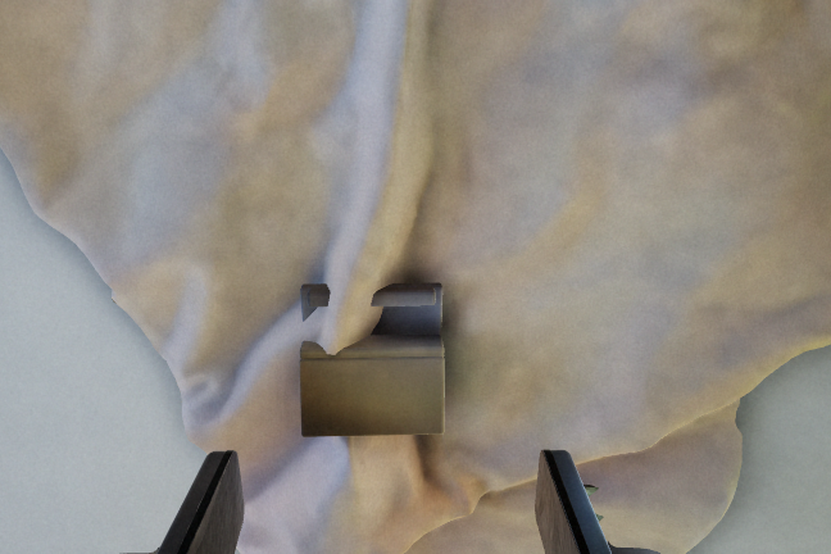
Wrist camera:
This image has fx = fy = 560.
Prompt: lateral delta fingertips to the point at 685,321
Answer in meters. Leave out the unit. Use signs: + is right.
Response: 0.090

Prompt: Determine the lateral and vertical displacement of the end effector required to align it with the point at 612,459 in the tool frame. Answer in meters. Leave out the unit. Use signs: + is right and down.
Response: 0.076, 0.036

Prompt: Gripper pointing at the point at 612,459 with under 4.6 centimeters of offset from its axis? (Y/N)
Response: N

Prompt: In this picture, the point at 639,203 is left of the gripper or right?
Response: right

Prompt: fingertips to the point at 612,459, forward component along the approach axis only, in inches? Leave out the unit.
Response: 1.8

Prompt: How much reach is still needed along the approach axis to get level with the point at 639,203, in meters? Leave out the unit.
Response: 0.046

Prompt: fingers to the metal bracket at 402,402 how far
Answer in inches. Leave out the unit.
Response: 1.1

